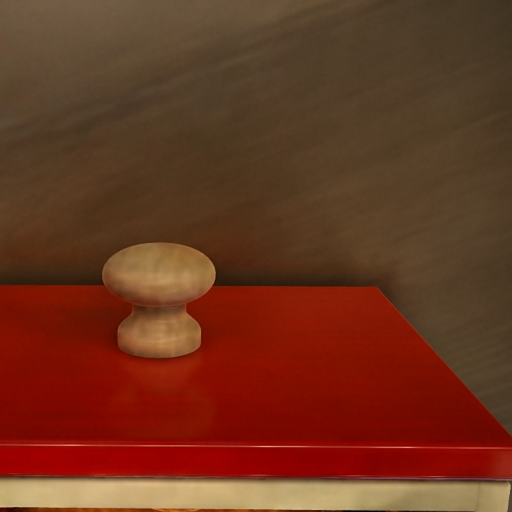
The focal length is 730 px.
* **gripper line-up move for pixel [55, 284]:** 2.8 cm to the left, 1.9 cm up.
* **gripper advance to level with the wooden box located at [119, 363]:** 0.5 cm.
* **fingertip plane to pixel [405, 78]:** 7.1 cm.
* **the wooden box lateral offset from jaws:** 0.5 cm to the left.
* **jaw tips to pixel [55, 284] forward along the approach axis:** 7.1 cm.
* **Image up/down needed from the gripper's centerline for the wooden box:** Up.
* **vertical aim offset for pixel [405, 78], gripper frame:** 7.5 cm up.
